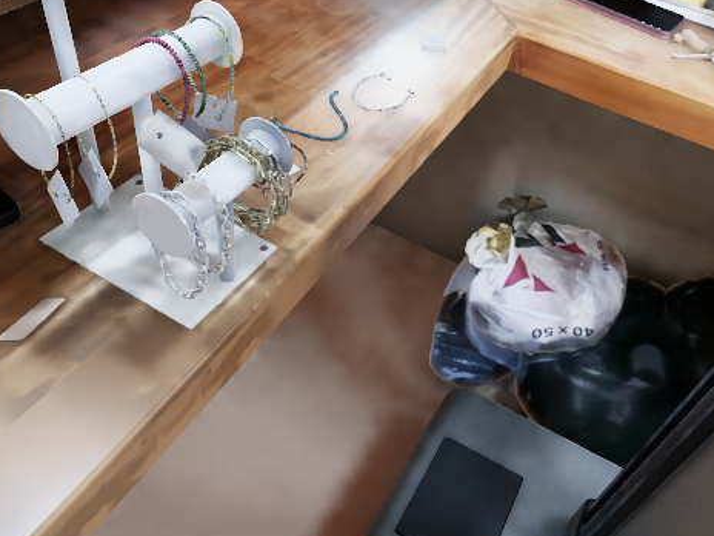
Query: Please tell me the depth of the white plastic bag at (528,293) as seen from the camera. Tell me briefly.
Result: Somewhere near 1.22 meters.
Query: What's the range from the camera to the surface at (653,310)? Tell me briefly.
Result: Close to 1.32 meters.
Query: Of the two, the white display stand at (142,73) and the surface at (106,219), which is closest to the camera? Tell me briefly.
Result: Pretty sure it's the white display stand at (142,73).
